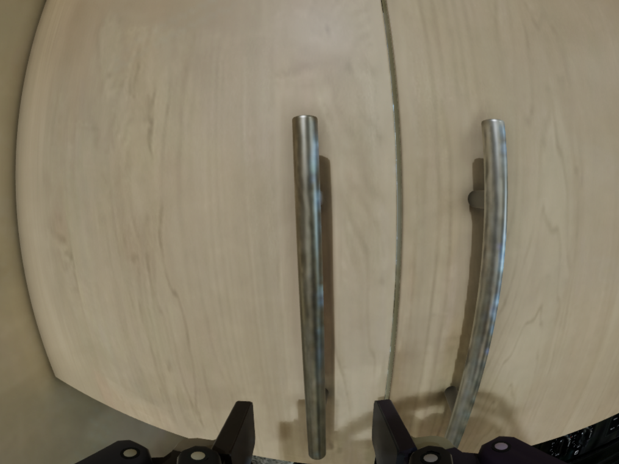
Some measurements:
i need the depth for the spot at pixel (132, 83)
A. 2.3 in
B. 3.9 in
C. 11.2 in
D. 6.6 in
D
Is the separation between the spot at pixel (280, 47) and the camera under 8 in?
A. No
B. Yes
B
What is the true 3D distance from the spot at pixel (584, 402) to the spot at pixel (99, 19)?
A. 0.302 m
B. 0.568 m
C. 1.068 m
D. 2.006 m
B
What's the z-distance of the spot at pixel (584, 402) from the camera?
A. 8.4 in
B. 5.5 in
B
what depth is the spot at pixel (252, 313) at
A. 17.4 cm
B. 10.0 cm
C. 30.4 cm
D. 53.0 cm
A
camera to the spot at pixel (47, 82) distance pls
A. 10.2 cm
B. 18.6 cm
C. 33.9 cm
B
